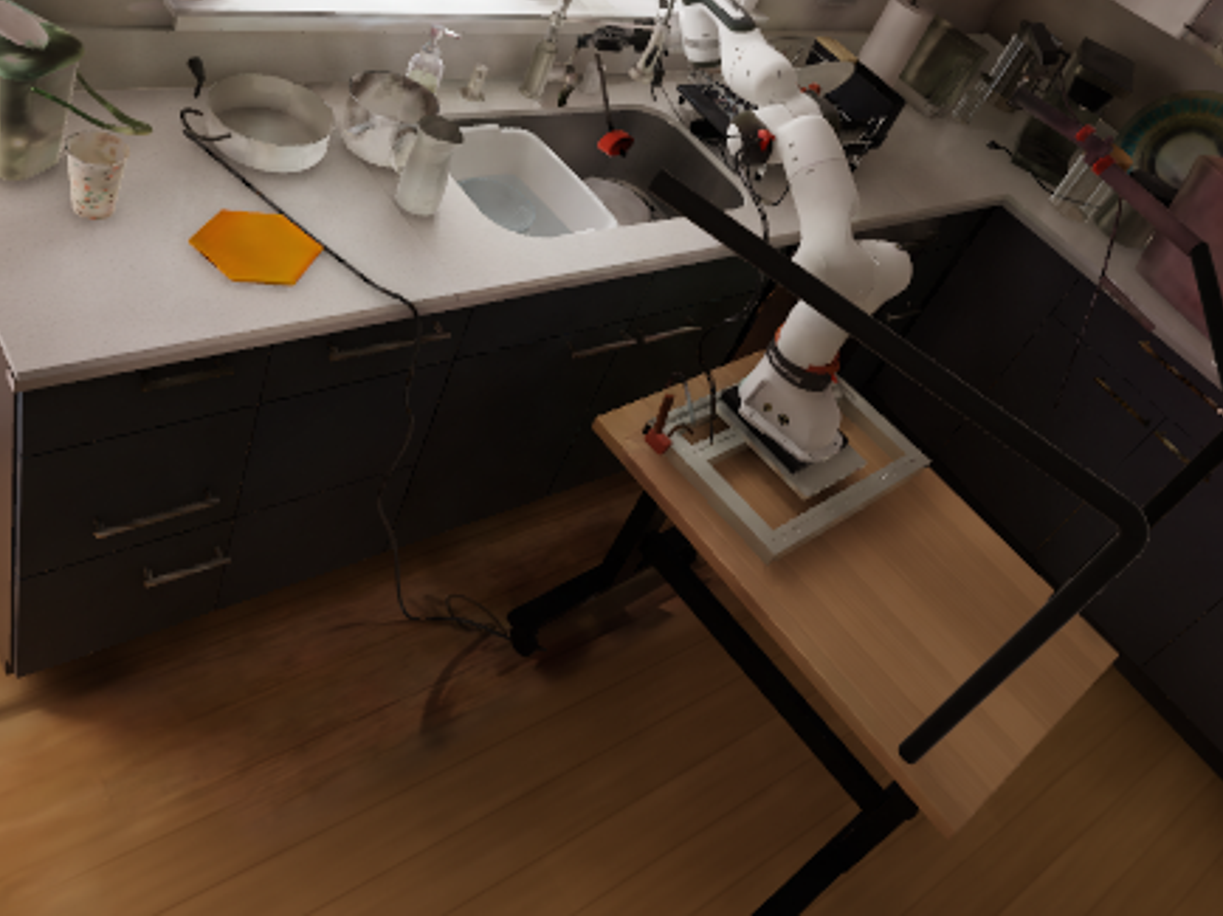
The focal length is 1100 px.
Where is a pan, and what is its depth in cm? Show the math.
Pixel: (263, 125)
Opposite edges: (206, 102), (326, 142)
Span in the image = √((326 - 206)² + (142 - 102)²) = 126 px
Actual span ≈ 21.7 cm
Distance from the camera = focal length × actual span / span in the image = 1100 × 21.7 / 126 = 189.4 cm
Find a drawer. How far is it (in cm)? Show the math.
Pixel: (60, 505)
Opposite edges: (17, 515), (244, 469)
Span in the image = √((244 - 17)² + (515 - 469)²) = 232 px
Actual span ≈ 35.8 cm
Distance from the camera = focal length × actual span / span in the image = 1100 × 35.8 / 232 = 169.7 cm
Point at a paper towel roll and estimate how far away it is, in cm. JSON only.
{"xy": [897, 40], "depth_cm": 298.1}
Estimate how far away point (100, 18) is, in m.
1.86
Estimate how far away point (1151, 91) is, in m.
3.28
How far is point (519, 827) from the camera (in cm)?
219.6
